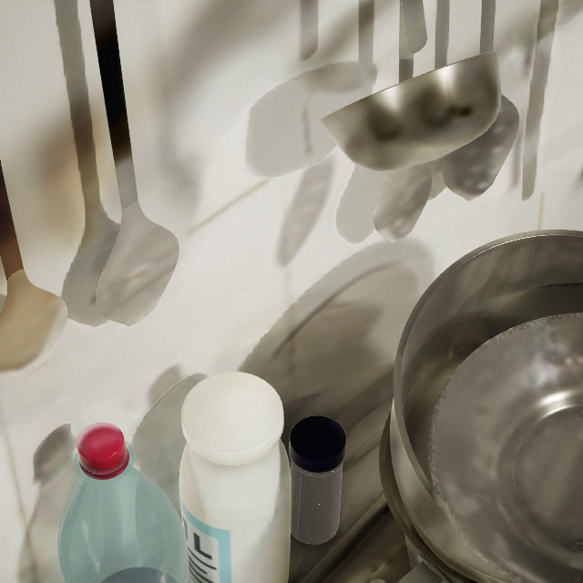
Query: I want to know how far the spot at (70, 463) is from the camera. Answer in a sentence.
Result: Measured from the camera, the spot at (70, 463) is 4.5 ft away.
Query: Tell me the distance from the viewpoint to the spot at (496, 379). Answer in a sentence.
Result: Along the camera's viewing axis, the spot at (496, 379) is 4.5 ft out.
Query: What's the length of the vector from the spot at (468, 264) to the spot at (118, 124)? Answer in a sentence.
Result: The Euclidean distance from the spot at (468, 264) to the spot at (118, 124) measures 1.1 ft.
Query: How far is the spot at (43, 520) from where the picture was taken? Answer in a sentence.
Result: The camera sees the spot at (43, 520) at a depth of 4.5 ft.
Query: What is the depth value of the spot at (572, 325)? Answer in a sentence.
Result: Along the camera's viewing axis, the spot at (572, 325) is 4.6 ft out.
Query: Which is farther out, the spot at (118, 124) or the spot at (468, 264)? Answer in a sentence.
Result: Looking at the spot at (118, 124) and the spot at (468, 264), the one further back is the spot at (468, 264).
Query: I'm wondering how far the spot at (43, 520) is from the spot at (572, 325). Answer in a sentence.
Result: Measured in 3D, the distance from the spot at (572, 325) to the spot at (43, 520) is 1.2 ft.
